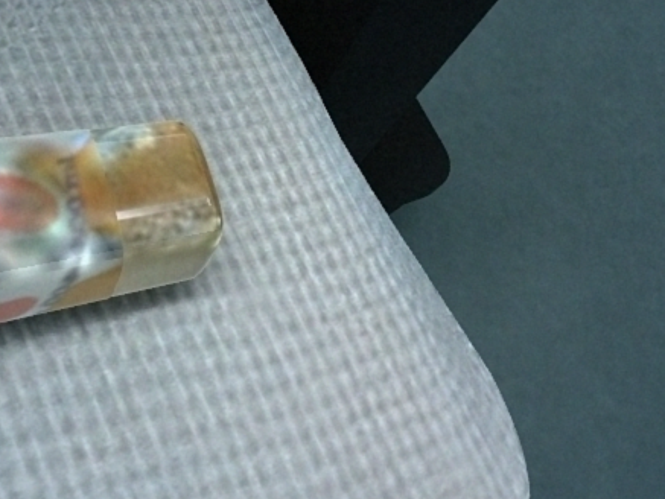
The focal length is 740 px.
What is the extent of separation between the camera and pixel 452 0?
0.565 m

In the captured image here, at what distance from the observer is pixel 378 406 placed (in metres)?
0.344

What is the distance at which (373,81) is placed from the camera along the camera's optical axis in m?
0.639

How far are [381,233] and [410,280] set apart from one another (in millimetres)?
28

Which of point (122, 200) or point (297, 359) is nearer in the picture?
point (122, 200)

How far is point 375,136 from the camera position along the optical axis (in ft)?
2.550

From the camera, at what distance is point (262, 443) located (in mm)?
317

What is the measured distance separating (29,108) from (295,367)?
166 mm

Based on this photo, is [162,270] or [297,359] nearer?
[162,270]

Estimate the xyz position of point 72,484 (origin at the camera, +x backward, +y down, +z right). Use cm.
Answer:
(-28.5, 8.7, -9.6)

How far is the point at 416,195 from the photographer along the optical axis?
3.760ft

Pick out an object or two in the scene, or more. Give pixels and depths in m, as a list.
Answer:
- amber drink bottle (98,224): 0.267 m

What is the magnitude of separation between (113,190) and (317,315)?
11.8 cm

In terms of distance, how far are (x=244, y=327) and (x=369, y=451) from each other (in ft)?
0.255

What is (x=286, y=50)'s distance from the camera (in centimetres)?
40.7

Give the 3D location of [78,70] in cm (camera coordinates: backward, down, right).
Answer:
(-35.3, -8.4, -12.0)

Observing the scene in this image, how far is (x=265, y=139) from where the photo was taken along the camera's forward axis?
378 millimetres

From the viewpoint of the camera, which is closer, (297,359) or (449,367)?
(297,359)
